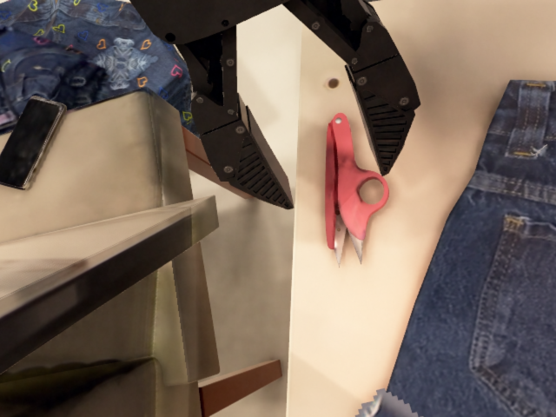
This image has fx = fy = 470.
Is the gap between the camera and the thread snips at pixel column 346, row 195 smaller than 20cm?
(A) Yes
(B) No
B
Say whether the black smartphone at pixel column 43, row 113 is located less than 160cm from the camera that shot this.
(A) No
(B) Yes
B
How far is the spot at column 279, row 65 from where the picture was taken?
(A) 78.5cm
(B) 123.7cm
(C) 49.8cm
(D) 31.6cm
B
distance from the black smartphone at pixel column 43, row 113 to the thread snips at pixel column 346, row 195?
(A) 44.6cm
(B) 22.7cm
(C) 31.9cm
(D) 62.5cm
D
Which one is closer to the lens, the spot at column 129, row 260 or the spot at column 228, row 86, in this image?
(A) the spot at column 228, row 86
(B) the spot at column 129, row 260
A
How far off is the spot at column 228, row 86 from the spot at column 39, row 254?
(A) 33.0cm
(B) 3.8cm
(C) 7.9cm
(D) 16.1cm
A
